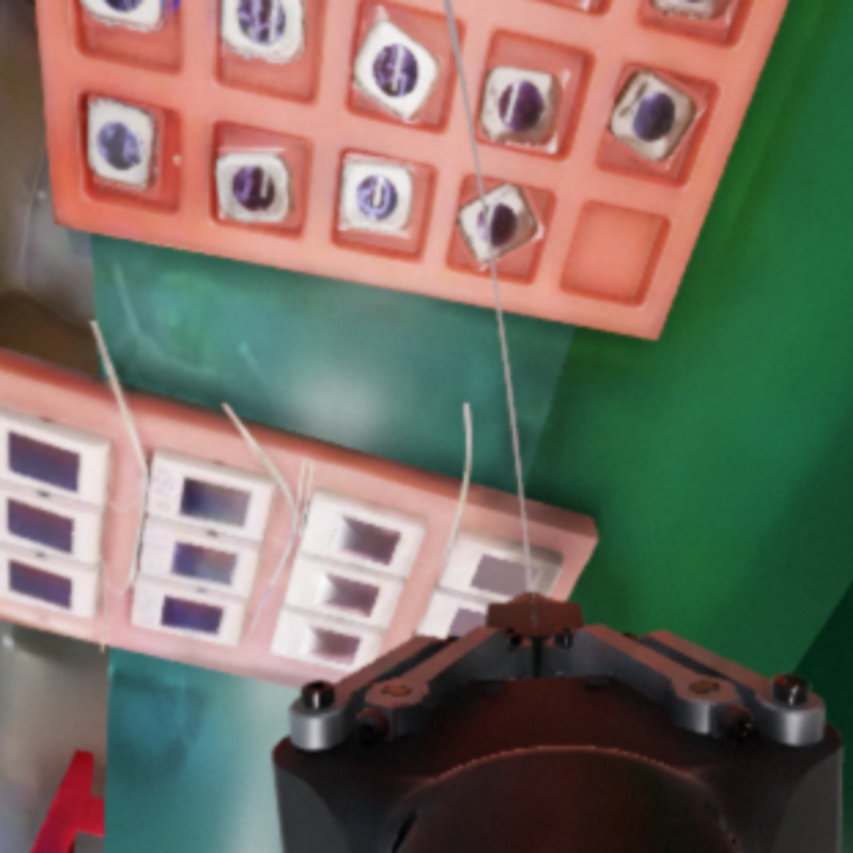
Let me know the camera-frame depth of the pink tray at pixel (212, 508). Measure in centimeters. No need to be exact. 53 cm
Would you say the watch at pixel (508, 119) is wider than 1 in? yep
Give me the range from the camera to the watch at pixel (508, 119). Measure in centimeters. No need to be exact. 42 cm
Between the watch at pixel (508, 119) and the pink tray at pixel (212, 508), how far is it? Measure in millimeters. 328 mm
